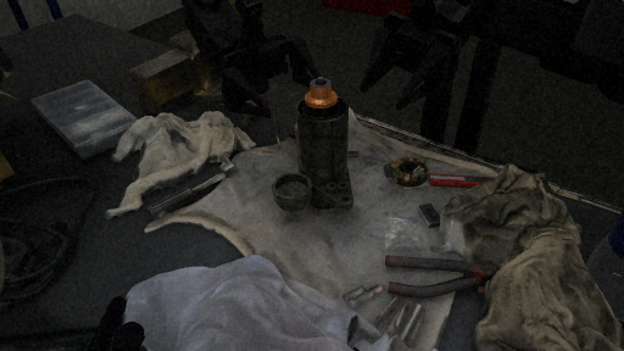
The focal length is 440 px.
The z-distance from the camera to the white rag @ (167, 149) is 65.0 cm.
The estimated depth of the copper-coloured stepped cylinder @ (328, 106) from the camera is 50.6 cm.
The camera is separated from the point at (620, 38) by 55.5 cm.
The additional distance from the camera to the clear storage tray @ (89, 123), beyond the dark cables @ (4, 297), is 23.5 cm.
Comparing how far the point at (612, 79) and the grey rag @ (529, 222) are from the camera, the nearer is the grey rag @ (529, 222).
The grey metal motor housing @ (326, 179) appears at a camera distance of 55.6 cm.
